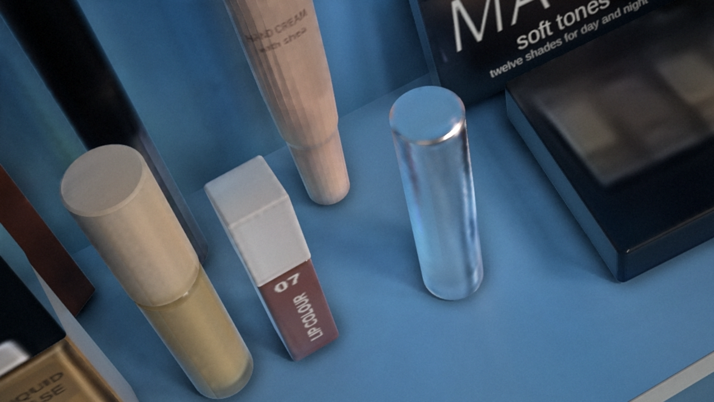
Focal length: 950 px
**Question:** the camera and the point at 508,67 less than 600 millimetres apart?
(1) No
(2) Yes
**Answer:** (2) Yes

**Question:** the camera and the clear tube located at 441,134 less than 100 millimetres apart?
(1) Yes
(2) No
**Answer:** (2) No

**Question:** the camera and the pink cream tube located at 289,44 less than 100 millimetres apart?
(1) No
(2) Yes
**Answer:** (1) No

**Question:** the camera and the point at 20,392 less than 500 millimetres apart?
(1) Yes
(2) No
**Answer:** (1) Yes

